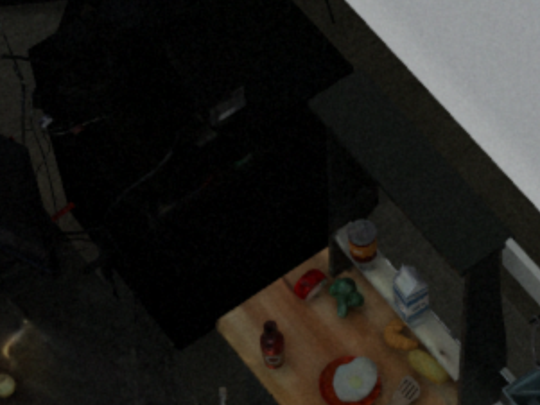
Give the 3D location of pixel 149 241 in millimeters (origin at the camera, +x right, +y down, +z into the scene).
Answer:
(-199, 64, 4755)

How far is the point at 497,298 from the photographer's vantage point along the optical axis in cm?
405.2

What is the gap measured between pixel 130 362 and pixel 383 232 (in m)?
0.845

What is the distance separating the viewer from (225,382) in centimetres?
501.3

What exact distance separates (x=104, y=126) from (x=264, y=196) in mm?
322

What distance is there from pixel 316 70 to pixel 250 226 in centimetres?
32.8

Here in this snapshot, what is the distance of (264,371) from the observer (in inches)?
172.61

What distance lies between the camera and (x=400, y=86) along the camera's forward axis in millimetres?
5309

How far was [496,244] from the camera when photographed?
12.839 ft

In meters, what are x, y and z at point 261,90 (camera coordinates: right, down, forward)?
(-0.015, -0.184, 4.698)

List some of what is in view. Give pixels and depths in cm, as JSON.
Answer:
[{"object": "red plate", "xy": [325, 393], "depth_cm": 434.8}]

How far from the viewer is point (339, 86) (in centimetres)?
406.6

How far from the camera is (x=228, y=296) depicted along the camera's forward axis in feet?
16.445

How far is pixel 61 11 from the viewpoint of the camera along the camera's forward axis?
5.450 meters
